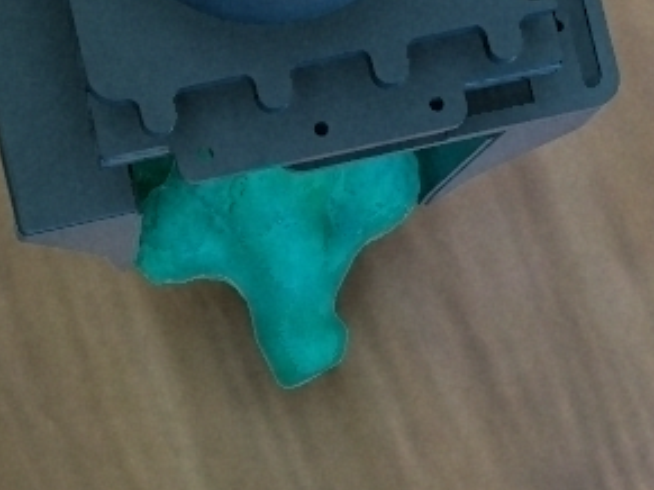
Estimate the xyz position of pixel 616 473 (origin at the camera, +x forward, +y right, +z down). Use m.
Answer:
(0.940, 0.054, 0.042)

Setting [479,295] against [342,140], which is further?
[479,295]

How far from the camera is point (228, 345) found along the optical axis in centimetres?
95.3

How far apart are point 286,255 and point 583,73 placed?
79 mm

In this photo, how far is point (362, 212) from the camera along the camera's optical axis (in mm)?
930

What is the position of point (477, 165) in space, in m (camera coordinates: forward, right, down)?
(0.908, 0.027, -0.014)

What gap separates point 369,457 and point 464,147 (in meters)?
0.07

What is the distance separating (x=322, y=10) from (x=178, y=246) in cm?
9.2

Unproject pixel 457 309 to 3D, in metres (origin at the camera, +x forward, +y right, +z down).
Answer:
(0.955, 0.025, 0.012)

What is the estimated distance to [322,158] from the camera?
0.86 m

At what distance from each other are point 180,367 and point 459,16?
127mm

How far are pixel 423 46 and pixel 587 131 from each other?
12.1cm

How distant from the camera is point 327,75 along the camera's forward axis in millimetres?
853

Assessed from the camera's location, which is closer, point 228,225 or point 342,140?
point 342,140

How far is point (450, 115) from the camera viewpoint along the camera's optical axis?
0.85m

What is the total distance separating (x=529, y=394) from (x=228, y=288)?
6.1 centimetres

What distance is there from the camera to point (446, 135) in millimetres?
867

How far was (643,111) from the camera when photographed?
38.32 inches

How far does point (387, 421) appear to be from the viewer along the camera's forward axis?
946 mm

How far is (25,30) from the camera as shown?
2.844 feet
